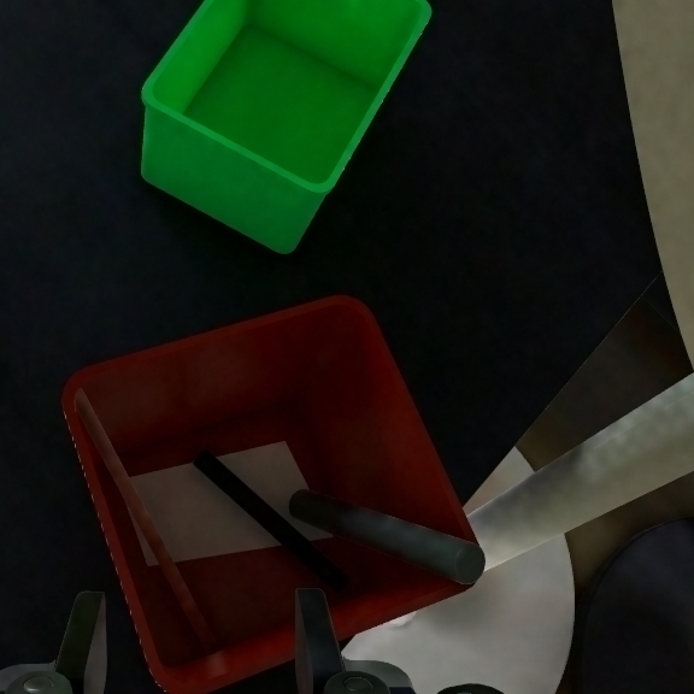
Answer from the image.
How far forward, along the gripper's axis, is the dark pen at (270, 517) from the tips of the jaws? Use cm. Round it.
Roughly 22cm.

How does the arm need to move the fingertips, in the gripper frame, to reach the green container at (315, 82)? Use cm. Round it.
6cm right / 15cm up / 38cm forward.

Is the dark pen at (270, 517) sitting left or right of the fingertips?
Right.

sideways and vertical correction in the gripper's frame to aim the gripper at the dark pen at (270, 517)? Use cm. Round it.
3cm right / 6cm down.

